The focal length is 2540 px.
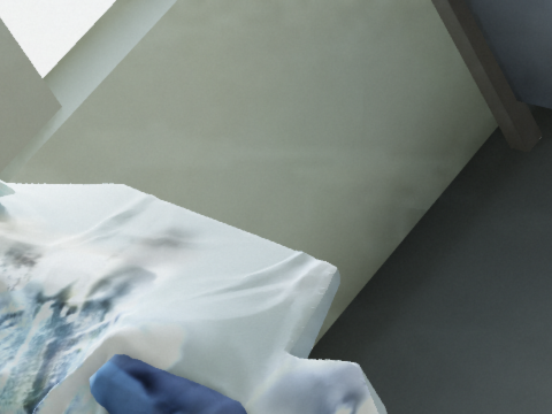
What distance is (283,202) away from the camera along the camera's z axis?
4212mm

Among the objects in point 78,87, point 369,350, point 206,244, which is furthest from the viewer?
point 369,350

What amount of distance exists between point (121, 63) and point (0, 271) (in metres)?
1.134

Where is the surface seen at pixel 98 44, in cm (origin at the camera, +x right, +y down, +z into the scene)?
(-27.8, -25.5, 398.8)

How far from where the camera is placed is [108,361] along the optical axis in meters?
2.597

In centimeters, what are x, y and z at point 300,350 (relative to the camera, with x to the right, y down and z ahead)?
(2.6, 14.8, 263.3)

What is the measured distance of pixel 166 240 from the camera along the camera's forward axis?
2844 millimetres

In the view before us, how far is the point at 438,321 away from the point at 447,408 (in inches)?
8.12

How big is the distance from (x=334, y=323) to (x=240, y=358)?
1.751 m

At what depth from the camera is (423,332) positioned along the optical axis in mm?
4225

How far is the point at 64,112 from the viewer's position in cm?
389.2

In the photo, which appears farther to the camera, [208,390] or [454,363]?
[454,363]

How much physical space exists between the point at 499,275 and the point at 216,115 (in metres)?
0.561

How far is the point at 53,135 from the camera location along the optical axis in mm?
3865

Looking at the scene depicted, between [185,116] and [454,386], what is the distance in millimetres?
615

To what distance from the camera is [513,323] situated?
414.3 cm

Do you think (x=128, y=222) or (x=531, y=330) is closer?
(x=128, y=222)

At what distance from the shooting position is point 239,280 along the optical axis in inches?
106.97

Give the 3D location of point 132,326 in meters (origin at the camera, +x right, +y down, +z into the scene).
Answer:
(-0.148, 0.123, 2.630)

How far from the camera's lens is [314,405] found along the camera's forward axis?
8.336 ft

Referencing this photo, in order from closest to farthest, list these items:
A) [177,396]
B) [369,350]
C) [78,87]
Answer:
1. [177,396]
2. [78,87]
3. [369,350]

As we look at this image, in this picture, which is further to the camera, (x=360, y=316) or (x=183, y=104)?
(x=360, y=316)

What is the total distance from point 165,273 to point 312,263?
16.5 cm
